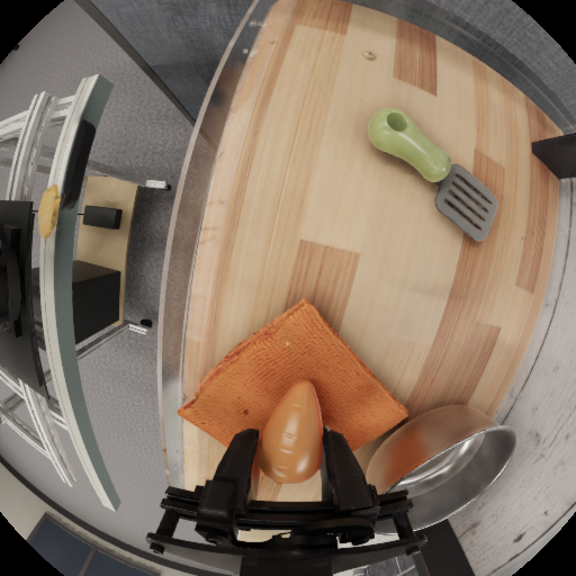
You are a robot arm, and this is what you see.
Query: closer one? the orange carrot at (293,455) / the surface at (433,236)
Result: orange carrot at (293,455)
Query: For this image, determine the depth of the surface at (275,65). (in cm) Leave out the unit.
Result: 9.9
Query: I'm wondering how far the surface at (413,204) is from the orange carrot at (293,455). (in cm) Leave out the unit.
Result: 13.4
